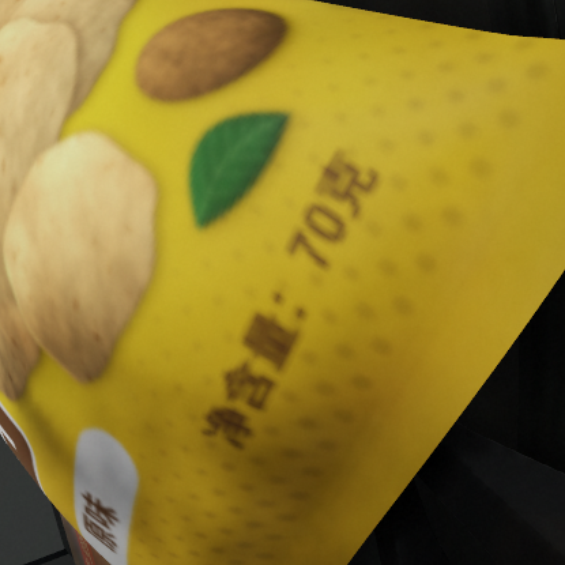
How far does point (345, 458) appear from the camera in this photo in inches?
4.19

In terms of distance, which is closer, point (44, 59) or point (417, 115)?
point (417, 115)

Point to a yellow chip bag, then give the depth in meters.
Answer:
(79, 207), 0.101 meters

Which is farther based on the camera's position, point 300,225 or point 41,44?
point 41,44

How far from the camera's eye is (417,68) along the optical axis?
3.22 inches

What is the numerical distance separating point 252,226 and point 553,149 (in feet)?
0.130

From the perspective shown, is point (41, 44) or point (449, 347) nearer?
point (449, 347)

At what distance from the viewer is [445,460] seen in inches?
4.13

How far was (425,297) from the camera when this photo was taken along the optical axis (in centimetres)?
8.7

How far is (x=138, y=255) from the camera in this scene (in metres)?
0.097

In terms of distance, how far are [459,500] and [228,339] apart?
0.044m

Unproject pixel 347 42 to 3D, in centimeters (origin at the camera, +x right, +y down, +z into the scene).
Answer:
(1.0, -3.2, 8.8)

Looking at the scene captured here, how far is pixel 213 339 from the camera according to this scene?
0.096 m

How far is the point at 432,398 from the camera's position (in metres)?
0.090

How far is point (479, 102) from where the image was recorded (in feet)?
0.256

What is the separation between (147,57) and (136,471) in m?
0.074

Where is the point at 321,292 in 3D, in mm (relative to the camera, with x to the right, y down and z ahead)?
(5, 1, 89)

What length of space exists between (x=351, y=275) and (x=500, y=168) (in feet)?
0.075
